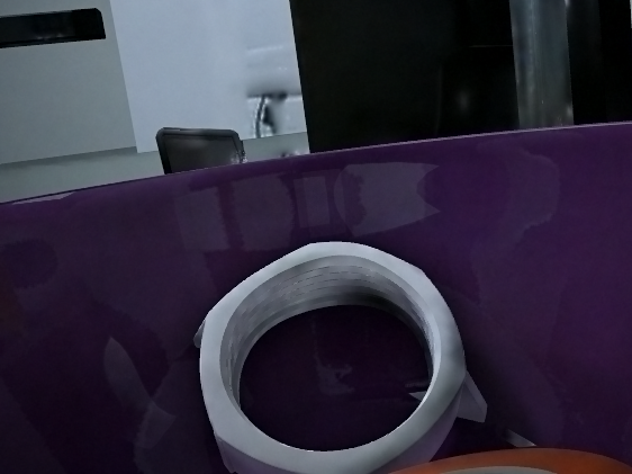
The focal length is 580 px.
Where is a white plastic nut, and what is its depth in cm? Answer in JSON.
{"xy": [256, 298], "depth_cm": 13.2}
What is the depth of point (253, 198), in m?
0.15
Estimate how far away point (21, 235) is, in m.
0.12
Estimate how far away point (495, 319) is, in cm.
13.2
